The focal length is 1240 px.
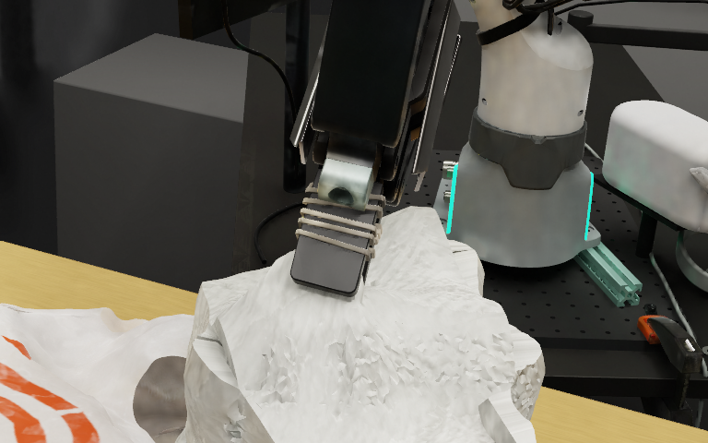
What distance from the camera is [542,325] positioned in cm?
123.8

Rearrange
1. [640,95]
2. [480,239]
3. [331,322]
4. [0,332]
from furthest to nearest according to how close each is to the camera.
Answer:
[640,95], [480,239], [0,332], [331,322]

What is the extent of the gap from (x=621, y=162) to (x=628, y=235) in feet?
0.419

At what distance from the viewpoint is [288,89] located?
1394 millimetres

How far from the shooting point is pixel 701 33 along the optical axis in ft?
4.885

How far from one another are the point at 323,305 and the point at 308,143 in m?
0.061

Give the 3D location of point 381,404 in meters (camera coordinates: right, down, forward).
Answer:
(0.009, 0.059, 0.400)

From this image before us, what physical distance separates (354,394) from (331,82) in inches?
3.92

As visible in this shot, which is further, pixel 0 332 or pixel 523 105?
pixel 523 105

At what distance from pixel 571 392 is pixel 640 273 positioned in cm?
21.8

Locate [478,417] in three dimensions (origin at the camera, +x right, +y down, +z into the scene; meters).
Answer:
(0.041, 0.065, 0.412)

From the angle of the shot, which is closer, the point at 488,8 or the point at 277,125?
the point at 488,8

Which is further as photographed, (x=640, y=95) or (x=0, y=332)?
(x=640, y=95)

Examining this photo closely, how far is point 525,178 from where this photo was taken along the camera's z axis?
125.4cm

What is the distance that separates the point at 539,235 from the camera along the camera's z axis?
50.39 inches

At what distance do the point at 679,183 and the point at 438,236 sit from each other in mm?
851

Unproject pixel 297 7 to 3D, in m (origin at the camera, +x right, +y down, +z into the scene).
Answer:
(-0.063, -0.239, 1.391)

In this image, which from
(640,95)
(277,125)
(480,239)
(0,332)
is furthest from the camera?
(640,95)

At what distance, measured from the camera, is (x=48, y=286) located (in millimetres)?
1181

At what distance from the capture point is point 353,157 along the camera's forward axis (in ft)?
1.273

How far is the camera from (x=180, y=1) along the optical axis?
1159 mm

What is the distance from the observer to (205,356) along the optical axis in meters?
0.400

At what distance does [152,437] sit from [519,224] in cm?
47.8
